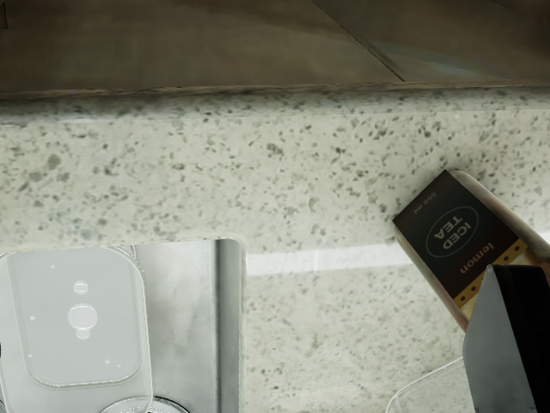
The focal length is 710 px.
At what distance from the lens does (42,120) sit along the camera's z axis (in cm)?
40.6

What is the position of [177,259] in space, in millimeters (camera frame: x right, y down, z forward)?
(-88, 47, 638)

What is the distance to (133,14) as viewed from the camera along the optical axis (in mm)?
782

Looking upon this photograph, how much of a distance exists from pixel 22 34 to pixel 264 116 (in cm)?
37.1

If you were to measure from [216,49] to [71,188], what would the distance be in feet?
0.891

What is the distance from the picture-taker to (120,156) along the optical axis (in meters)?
0.423

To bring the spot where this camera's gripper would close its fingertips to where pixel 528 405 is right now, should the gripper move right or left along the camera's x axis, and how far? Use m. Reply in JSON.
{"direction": "right", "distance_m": 0.037}

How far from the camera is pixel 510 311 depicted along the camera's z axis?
9.3 centimetres

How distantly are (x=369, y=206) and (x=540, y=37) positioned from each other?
0.370 metres

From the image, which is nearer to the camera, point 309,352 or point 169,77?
point 309,352

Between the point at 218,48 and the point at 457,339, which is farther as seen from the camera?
the point at 218,48

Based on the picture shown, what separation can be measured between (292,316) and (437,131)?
16.0 cm

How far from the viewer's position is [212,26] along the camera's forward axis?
737 millimetres

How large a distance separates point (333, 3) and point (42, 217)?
0.540 m

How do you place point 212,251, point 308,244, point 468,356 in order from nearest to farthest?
point 468,356, point 308,244, point 212,251

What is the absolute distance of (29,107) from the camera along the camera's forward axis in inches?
15.95

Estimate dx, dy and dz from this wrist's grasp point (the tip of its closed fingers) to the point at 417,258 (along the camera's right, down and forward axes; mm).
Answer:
(94, 23, 325)

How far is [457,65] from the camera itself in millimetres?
625

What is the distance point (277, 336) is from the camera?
503mm

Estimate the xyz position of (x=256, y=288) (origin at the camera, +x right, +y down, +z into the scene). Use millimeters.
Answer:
(-13, 55, 482)

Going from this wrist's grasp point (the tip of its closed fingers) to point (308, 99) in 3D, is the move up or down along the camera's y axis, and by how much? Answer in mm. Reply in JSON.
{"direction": "up", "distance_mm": 74}

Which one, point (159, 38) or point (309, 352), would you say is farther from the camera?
point (159, 38)

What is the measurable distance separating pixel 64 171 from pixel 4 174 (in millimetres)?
34

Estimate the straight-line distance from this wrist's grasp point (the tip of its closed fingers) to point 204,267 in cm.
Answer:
53.8

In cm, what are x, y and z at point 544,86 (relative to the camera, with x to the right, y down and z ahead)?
(17.3, -7.7, 46.3)

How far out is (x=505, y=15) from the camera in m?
0.821

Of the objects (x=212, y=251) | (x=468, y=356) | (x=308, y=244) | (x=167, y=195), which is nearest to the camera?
(x=468, y=356)
